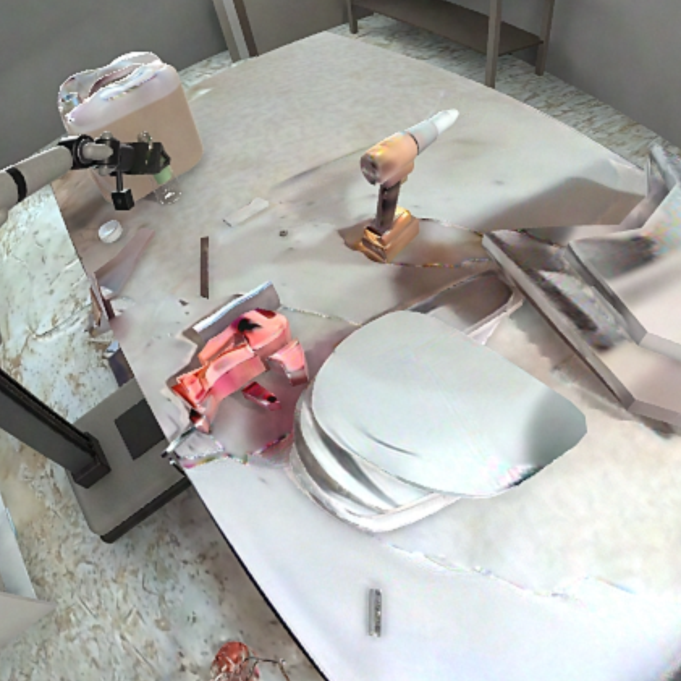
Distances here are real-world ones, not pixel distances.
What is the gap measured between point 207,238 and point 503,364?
0.66 metres

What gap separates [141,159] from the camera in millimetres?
918

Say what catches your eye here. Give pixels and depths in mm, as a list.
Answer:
- orange cordless drill [384,162]: 744 mm
- white curved shell [398,397]: 685 mm

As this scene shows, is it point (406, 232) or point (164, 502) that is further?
point (164, 502)

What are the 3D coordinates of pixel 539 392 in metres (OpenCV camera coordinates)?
(0.280, 0.070, 0.662)

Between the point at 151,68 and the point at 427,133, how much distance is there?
25.47 inches

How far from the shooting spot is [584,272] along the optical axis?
74.7cm

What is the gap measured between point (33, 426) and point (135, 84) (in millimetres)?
990

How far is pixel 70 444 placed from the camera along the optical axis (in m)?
1.43

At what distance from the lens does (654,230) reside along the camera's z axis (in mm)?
755

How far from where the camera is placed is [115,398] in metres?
1.78

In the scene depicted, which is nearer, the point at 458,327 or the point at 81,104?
the point at 458,327

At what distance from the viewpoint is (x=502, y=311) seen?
0.78m

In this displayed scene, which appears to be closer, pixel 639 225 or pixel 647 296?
pixel 647 296

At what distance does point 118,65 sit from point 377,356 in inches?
38.14

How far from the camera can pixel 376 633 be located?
22.42 inches

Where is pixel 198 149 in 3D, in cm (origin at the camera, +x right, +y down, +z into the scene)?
(-35.6, -48.0, 115.6)

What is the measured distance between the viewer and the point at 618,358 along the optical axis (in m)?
0.67
